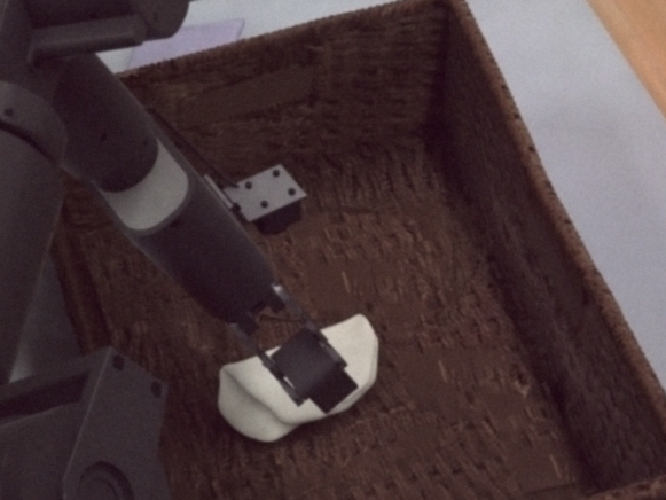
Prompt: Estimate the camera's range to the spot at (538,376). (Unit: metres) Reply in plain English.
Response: Depth: 1.27 m.

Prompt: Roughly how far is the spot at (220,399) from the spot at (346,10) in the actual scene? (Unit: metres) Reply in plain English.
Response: Best guess: 0.35 m.

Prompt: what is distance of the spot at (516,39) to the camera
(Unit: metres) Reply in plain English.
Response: Somewhere near 1.47 m.

